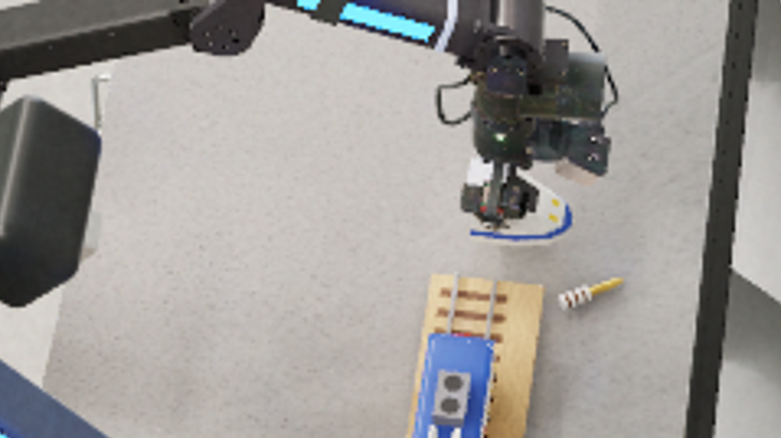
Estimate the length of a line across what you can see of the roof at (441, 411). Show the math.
Real size ≈ 5.9 cm
Endpoints: (418, 408), (483, 418)
Size in pixels = √((483 − 418)² + (418 − 408)²) = 66 px
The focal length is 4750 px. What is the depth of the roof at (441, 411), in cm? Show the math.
Depth = focal length × real size / size in pixels = 4750 × 5.9 / 66 = 424.6 cm
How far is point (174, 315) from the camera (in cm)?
441.5
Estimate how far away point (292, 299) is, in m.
4.425
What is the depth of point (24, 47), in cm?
420.2
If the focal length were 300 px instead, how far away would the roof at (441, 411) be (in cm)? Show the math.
Depth = focal length × real size / size in pixels = 300 × 5.9 / 66 = 26.8 cm
